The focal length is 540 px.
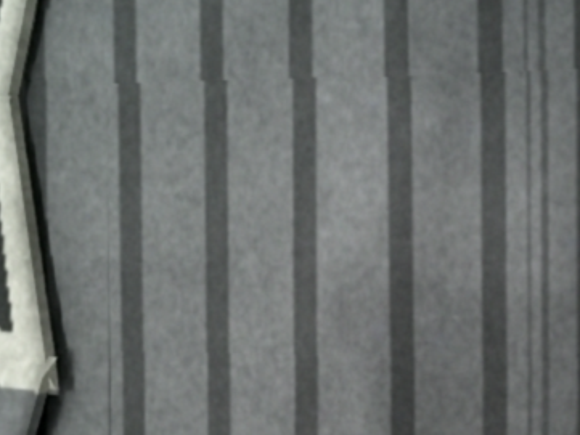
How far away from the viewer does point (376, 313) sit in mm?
148

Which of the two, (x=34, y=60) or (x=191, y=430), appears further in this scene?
(x=34, y=60)

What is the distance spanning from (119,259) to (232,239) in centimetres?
3.5

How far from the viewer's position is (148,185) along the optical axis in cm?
17.3

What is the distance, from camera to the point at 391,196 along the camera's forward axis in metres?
0.151

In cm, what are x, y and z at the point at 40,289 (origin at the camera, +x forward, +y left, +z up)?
(17.4, 6.9, -2.3)

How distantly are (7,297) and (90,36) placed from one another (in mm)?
80

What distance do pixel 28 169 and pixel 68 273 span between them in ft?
0.105

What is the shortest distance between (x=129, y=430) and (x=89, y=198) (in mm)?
70

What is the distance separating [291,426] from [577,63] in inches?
5.07

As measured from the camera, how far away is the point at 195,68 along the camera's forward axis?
6.80 inches

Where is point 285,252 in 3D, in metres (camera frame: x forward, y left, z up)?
(0.158, 0.000, -0.011)

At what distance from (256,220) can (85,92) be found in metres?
0.063

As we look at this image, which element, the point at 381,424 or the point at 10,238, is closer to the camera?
the point at 381,424

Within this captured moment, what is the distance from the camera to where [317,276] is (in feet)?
0.507

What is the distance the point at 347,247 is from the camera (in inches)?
6.03

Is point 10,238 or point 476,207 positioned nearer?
point 476,207

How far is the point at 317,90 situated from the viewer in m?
0.161

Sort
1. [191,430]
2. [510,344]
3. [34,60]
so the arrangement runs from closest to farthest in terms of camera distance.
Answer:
[510,344]
[191,430]
[34,60]

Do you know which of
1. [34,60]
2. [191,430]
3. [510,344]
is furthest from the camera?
[34,60]

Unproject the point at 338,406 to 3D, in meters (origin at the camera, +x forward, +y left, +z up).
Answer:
(0.148, -0.014, -0.054)

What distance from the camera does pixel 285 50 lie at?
165mm

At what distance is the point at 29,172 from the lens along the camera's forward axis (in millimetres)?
184
